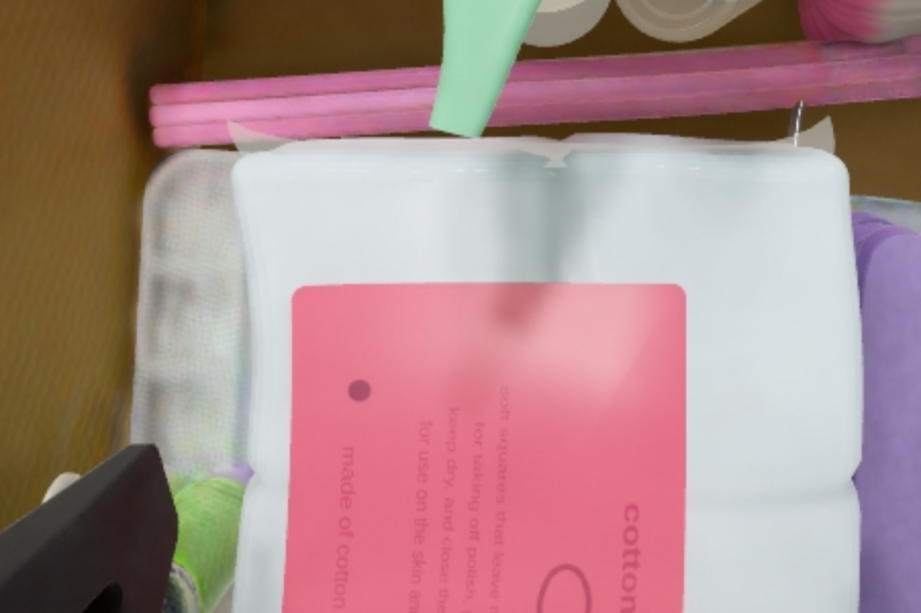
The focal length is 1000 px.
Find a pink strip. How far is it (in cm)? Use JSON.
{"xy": [538, 84], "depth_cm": 19.1}
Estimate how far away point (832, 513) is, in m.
0.15
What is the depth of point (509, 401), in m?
0.15
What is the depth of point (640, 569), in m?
0.15
